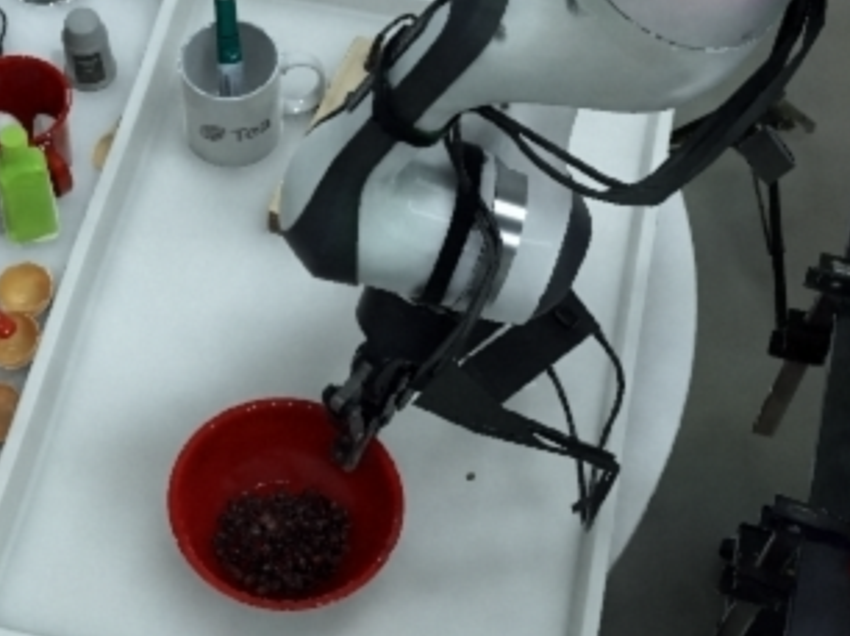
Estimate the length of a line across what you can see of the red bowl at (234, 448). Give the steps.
Physical size ~ 16.2 cm
Edge pixels: (183, 447), (384, 563)
Size in pixels = sqrt((384 - 183)**2 + (563 - 447)**2) = 232 px
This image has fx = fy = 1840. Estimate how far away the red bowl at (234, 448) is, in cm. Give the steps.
Depth = focal length * physical size / size in pixels = 1840 * 16.2 / 232 = 128.5 cm
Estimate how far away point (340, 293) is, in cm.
146.3
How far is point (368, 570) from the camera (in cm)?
124.2
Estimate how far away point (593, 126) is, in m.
1.562
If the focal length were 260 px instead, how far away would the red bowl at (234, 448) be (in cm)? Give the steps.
Depth = focal length * physical size / size in pixels = 260 * 16.2 / 232 = 18.2 cm
